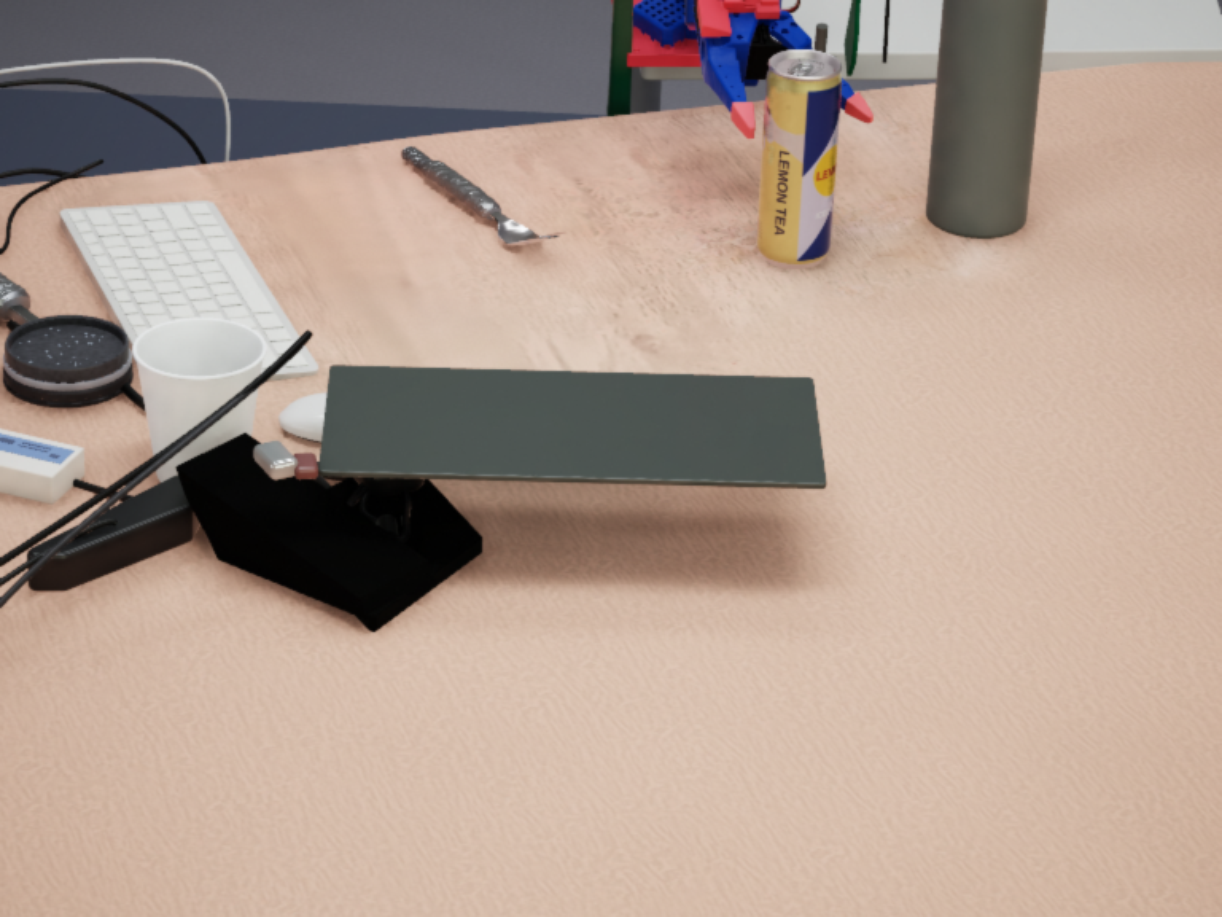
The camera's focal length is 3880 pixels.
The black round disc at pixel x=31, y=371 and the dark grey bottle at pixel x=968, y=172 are 0.7 m apart.
